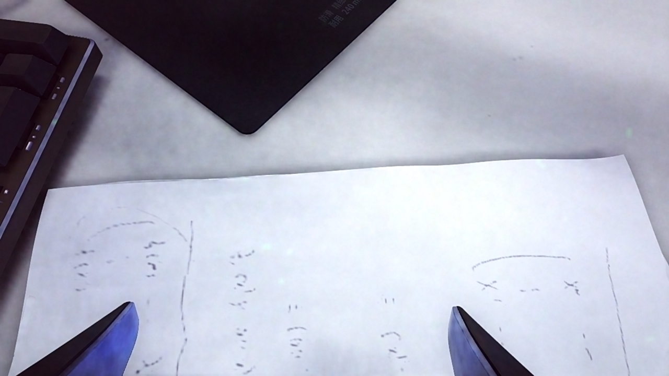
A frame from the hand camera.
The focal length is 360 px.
Input: i need the depth for point x=619, y=132
Tell me briefly.
Output: Around 21.4 centimetres.
Input: Along the camera's optical axis, how much farther is point x=171, y=103 than point x=362, y=263? Answer in a sentence.
Output: Point x=171, y=103 is 4.7 centimetres farther back.
Input: Point x=619, y=132 to point x=558, y=18, how far? Tell me briefly.
Output: Roughly 9.5 centimetres.
Input: what is distance of point x=558, y=18 to the camera
Answer in a sentence.
Output: Point x=558, y=18 sits about 25.2 centimetres away.
